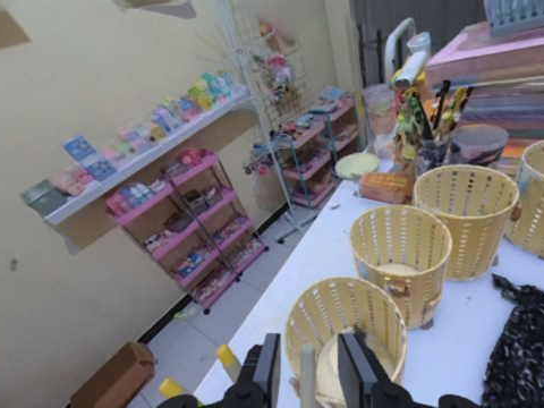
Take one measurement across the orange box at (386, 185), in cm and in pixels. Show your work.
Real span ≈ 4.9 cm
Opposite edges: (385, 202), (387, 172)
Span in pixels = √((387 − 385)² + (202 − 172)²) = 30 px
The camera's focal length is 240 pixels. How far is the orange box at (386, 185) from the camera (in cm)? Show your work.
Distance from the camera = focal length × real span / span in pixels = 240 × 4.9 / 30 = 39.2 cm
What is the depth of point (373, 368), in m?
0.10
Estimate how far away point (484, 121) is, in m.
0.32
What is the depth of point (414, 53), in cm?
52.2
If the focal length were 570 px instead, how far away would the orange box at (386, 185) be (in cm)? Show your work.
Distance from the camera = focal length × real span / span in pixels = 570 × 4.9 / 30 = 93.1 cm
